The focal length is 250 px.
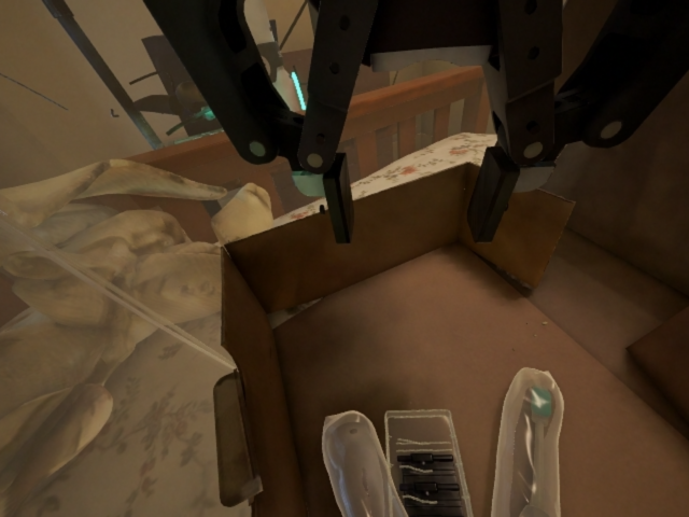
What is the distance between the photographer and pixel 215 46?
2.71 inches

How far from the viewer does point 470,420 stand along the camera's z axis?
17.7 centimetres

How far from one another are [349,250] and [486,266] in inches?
6.18

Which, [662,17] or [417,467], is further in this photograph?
[417,467]

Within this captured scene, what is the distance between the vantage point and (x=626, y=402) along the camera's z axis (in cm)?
16.5

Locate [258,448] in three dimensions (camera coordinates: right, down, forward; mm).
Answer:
(-44, 101, 138)

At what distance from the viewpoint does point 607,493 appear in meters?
0.14

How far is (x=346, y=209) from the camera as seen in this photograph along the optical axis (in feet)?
0.36

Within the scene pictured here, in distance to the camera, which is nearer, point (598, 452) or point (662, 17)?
point (662, 17)

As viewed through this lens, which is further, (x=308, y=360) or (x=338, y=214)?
(x=308, y=360)

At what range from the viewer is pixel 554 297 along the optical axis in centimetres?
22.9

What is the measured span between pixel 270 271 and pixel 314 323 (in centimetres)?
6.9

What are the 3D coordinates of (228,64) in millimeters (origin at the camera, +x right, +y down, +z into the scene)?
(-31, -53, 73)

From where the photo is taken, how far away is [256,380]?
17.2 centimetres

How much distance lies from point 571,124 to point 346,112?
7.0cm

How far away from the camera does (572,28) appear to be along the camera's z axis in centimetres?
20.2

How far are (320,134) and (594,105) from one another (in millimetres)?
83
